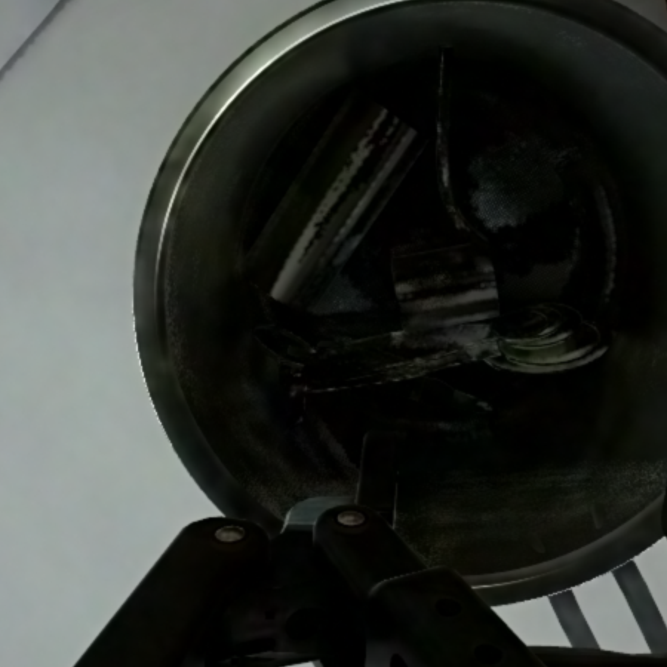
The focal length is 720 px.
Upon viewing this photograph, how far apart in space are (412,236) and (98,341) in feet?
0.458

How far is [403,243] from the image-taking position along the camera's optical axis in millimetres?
288

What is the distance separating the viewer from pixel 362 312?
297mm

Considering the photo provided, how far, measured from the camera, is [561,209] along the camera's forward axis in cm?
28.0

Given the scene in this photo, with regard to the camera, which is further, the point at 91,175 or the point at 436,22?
the point at 91,175

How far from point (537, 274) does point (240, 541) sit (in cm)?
21.1

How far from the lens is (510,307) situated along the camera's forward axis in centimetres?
29.2

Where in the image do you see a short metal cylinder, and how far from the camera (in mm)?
(472, 295), 261 mm

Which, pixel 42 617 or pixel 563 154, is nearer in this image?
pixel 563 154

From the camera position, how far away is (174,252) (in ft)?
0.664

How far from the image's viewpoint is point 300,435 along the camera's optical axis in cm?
26.7

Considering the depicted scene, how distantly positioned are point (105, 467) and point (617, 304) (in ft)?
0.760

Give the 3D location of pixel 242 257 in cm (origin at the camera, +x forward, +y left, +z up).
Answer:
(28.0, 3.4, 2.9)

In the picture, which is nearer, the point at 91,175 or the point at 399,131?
the point at 399,131

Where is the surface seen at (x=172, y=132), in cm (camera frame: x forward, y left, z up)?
(28.9, 6.2, 7.9)

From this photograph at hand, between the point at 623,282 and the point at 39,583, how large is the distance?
0.295 m

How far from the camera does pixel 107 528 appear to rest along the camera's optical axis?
0.338 metres

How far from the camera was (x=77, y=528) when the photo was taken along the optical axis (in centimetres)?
33.9
